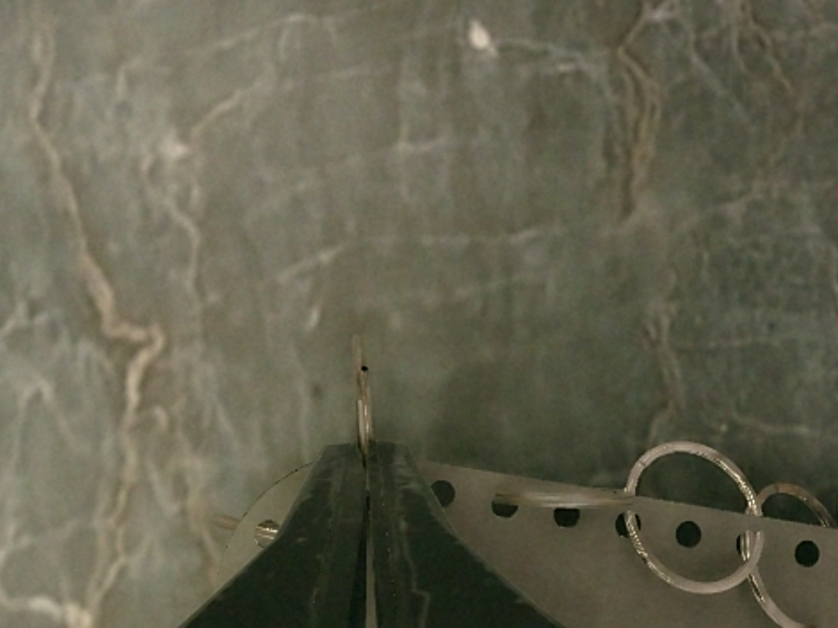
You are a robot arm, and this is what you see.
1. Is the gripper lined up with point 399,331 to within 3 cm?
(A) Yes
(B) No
(A)
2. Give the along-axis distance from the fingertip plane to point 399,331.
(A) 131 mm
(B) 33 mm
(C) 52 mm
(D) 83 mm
(B)
